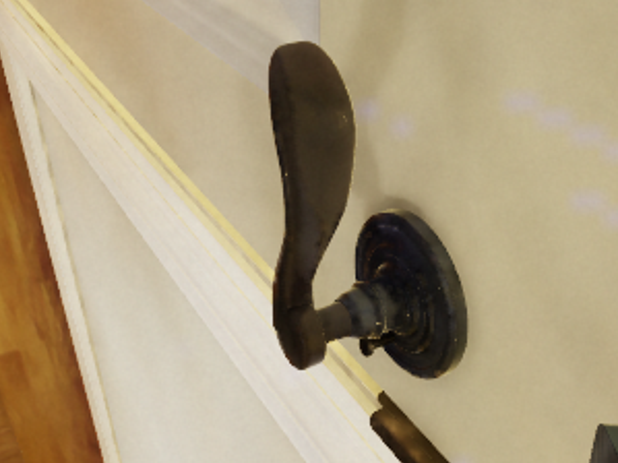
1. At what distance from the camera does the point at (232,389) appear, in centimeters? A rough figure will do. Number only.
53
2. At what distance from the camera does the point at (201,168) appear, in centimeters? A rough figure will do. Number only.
47
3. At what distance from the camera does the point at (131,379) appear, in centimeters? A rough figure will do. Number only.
93
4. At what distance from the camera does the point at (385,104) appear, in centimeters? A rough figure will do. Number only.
27
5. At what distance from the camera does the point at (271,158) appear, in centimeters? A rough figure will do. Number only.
37
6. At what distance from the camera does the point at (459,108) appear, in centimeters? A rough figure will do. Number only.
23
